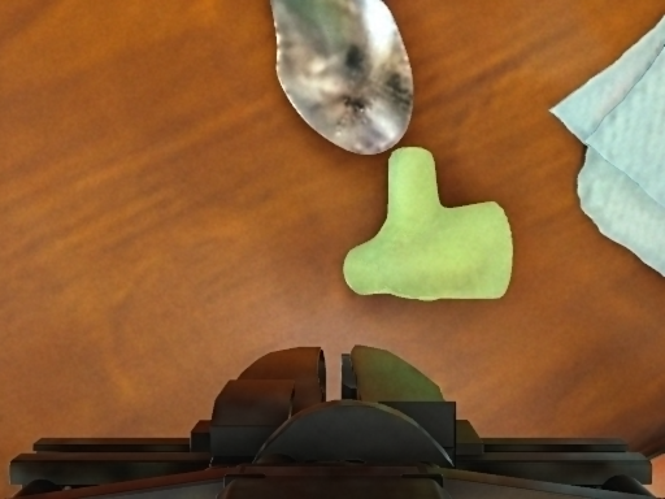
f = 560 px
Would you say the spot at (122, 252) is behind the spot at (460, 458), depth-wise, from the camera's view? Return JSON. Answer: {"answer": true}
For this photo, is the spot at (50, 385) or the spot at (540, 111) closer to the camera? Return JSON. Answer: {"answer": "spot at (540, 111)"}
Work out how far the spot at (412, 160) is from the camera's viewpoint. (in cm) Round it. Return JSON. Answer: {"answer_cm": 14}
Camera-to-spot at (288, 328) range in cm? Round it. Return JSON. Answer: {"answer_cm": 16}
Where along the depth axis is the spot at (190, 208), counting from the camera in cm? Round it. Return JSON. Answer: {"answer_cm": 15}
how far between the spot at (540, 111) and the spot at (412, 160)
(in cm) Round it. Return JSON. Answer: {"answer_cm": 4}
